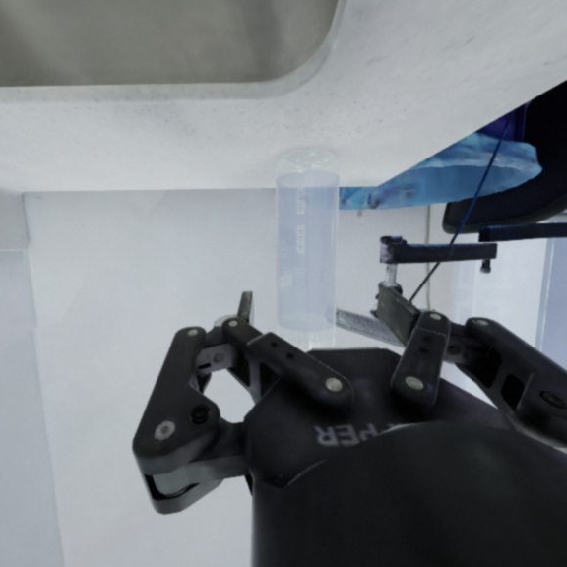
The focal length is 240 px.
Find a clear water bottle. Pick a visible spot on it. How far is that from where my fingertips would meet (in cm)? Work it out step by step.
Where the fingertips would meet: at (313, 292), depth ≈ 17.4 cm
Clear water bottle: at (313, 304), depth ≈ 25.1 cm
Forward = object depth - fingertip depth = 25.1 - 17.4 = 7.7 cm
Right of the fingertips ≈ 1.4 cm
Down from the fingertips ≈ 2.0 cm
Total distance = √(forward² + right² + down²) = √(7.7² + 1.4² + 2.0²) = 8.1 cm
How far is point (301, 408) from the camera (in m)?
0.074
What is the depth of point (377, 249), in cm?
102.6
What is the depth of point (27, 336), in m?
0.431
